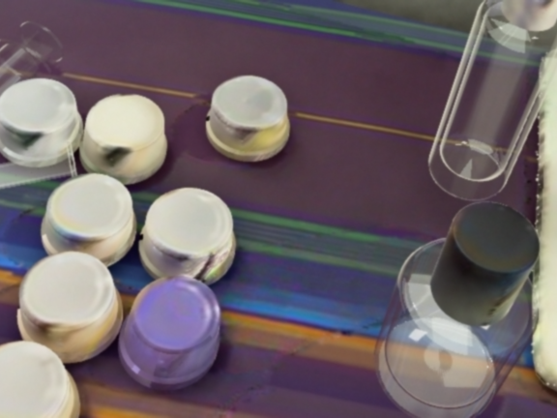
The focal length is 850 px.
Operator: How far does the camera sit from pixel column 169, row 284 in cm? No need to be exact. Number only.
Robot: 27
Operator: How far do you reckon pixel column 136, row 284 is from the clear glass bottle at column 501, row 127 in cm? No need to be exact. Number only.
Robot: 14
Operator: What distance separates the cream short cylinder at column 124, row 138 from the camera in cm? No need to be exact. Number only.
Robot: 31
